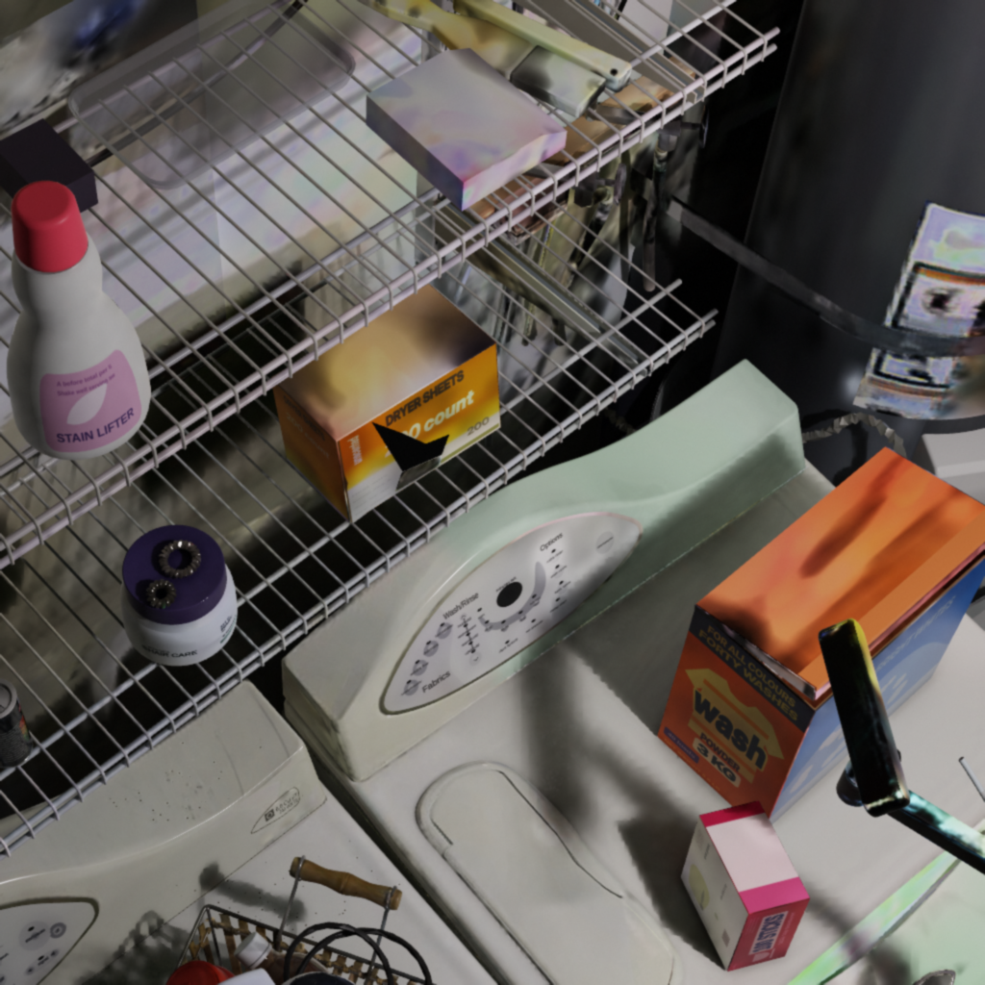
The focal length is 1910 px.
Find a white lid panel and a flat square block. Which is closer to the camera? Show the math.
White lid panel: pixel (492, 816), depth ≈ 196.8 cm
Flat square block: pixel (443, 114), depth ≈ 152.9 cm
Compare the depths: 152.9 < 196.8
Closer: flat square block
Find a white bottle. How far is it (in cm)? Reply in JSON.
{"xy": [58, 348], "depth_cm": 128.2}
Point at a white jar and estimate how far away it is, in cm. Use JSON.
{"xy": [211, 635], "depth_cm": 168.0}
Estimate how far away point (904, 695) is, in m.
2.05
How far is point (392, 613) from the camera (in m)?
1.96
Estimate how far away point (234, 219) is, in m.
1.85
